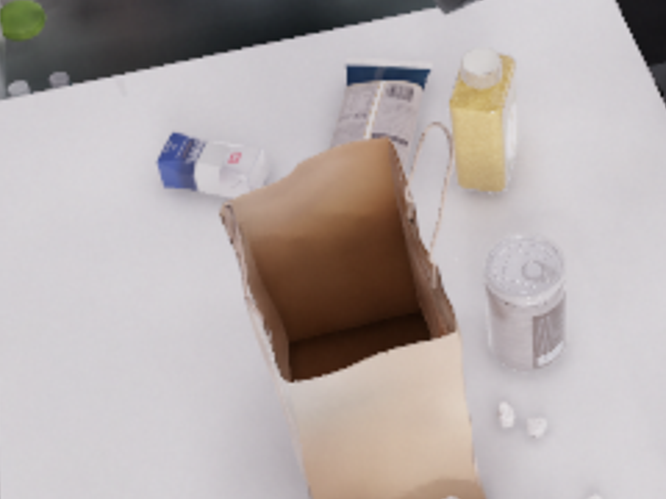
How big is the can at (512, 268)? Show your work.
True span ≈ 7.2 cm
Opposite edges: (483, 268), (566, 268)
Apparent span = 566 - 483 = 83 px
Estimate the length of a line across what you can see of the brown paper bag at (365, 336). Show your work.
True span ≈ 14.3 cm
Opposite edges: (266, 361), (455, 314)
Apparent span = sqrt((455 - 266)^2 + (361 - 314)^2) = 195 px
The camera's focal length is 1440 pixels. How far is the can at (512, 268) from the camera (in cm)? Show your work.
Distance from the camera = focal length * true span / apparent span = 1440 * 7.2 / 83 = 124.9 cm
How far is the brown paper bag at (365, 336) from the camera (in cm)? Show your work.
Distance from the camera = focal length * true span / apparent span = 1440 * 14.3 / 195 = 105.6 cm
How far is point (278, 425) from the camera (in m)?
1.291
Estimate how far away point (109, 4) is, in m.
2.720
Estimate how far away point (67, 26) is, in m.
2.681
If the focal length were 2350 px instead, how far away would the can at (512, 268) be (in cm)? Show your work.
Distance from the camera = focal length * true span / apparent span = 2350 * 7.2 / 83 = 203.9 cm
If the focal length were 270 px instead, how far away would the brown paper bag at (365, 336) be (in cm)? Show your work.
Distance from the camera = focal length * true span / apparent span = 270 * 14.3 / 195 = 19.8 cm
